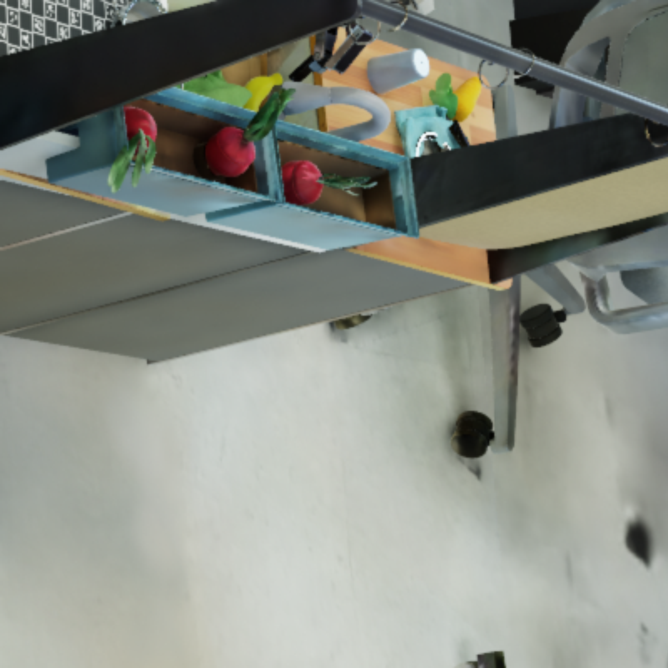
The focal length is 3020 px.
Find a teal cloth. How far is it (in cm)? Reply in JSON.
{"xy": [433, 121], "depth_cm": 385.7}
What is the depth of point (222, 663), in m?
4.236
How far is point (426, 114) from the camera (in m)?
3.859
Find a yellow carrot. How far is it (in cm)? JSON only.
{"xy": [461, 96], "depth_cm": 390.8}
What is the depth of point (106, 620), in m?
4.036
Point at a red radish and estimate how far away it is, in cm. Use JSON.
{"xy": [139, 134], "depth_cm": 307.5}
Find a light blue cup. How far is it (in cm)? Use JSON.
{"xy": [406, 64], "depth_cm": 375.4}
